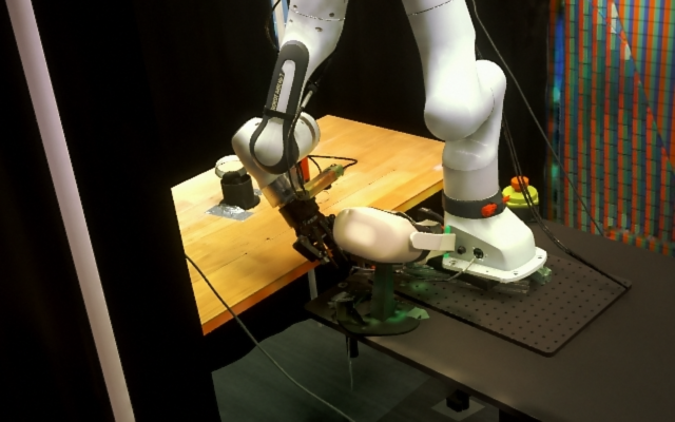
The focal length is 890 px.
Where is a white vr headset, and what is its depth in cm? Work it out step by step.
Position in the image: (364, 235)
Opposite edges: (333, 224), (454, 250)
Apparent size = √((454 − 333)² + (250 − 224)²) = 124 px
Actual size ≈ 24.1 cm
Depth = focal length × actual size ÷ apparent size = 890 × 24.1 ÷ 124 = 173.0 cm
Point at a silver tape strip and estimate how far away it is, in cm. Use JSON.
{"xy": [232, 210], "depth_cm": 223.0}
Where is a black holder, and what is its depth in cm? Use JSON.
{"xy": [244, 197], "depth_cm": 223.3}
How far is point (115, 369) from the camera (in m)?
1.390
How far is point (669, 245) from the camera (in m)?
2.442
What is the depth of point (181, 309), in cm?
141.6
